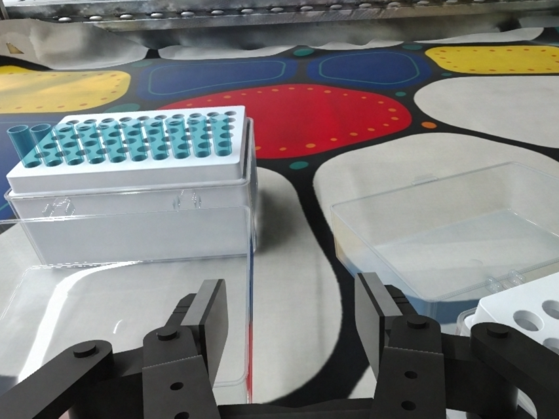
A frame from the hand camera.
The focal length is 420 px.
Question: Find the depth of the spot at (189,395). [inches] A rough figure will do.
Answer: 3

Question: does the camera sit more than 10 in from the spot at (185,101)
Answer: Yes.

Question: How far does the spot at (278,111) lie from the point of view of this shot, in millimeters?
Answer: 416

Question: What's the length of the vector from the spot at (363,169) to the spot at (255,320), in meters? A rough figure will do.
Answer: 0.16

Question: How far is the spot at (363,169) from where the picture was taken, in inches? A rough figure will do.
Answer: 12

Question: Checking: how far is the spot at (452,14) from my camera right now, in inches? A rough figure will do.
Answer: 23

